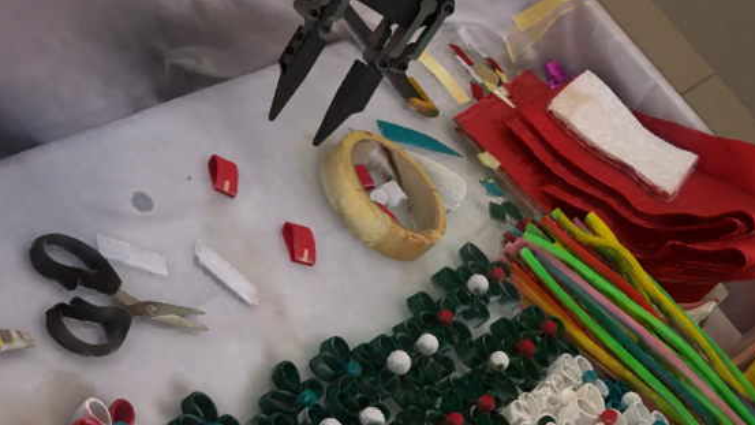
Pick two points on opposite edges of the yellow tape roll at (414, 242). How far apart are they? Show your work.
Real size ≈ 9.1 cm
Edges: (336, 143), (429, 248)
Size in pixels = √((429 − 336)² + (248 − 143)²) = 140 px
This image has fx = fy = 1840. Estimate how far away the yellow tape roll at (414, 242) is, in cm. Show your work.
Depth = focal length × real size ÷ size in pixels = 1840 × 9.1 ÷ 140 = 119.6 cm
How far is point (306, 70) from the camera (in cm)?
111.5
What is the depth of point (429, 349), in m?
1.104
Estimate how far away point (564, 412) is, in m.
1.152
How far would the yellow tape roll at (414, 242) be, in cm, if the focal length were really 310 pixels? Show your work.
Depth = focal length × real size ÷ size in pixels = 310 × 9.1 ÷ 140 = 20.1 cm
